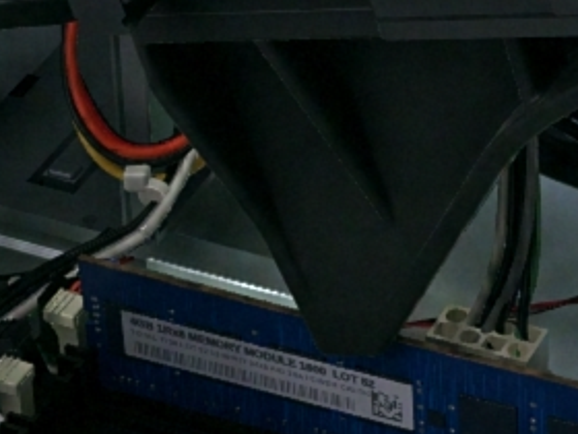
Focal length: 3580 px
[INFO] the ram module seen at 430,397 depth value: 59 cm.
[INFO] point 426,75 to the ram module seen at 430,397 straight line: 7 cm.
[INFO] range to point 527,135: 53 cm.
[INFO] sensor-to-point 304,50 distance: 54 cm.
[INFO] point 349,151 distance to camera: 55 cm.
[INFO] distance between point 527,135 and point 349,151: 4 cm.
